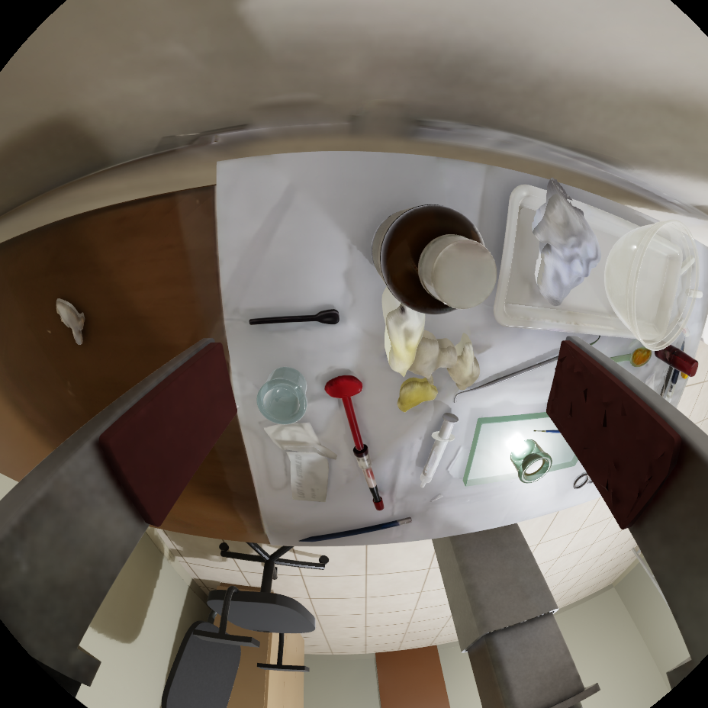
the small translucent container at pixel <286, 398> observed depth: 23.4 cm
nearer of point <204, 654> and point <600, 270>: Point <600, 270>
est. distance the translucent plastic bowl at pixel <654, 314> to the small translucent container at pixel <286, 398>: 33.7 cm
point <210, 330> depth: 22.4 cm
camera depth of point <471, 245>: 10.4 cm
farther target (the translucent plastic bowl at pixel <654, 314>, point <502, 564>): Point <502, 564>
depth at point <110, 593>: 93.0 cm
